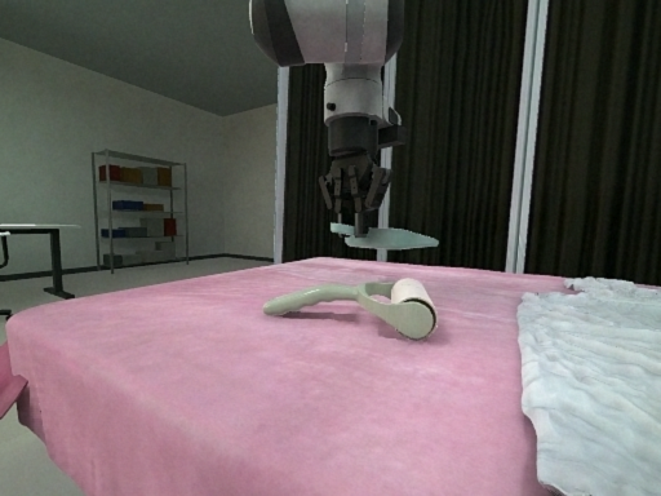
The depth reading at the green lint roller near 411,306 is 29.6 cm.
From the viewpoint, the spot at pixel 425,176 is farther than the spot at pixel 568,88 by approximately 31.8 cm.
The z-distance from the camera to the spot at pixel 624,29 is 77.5 cm.
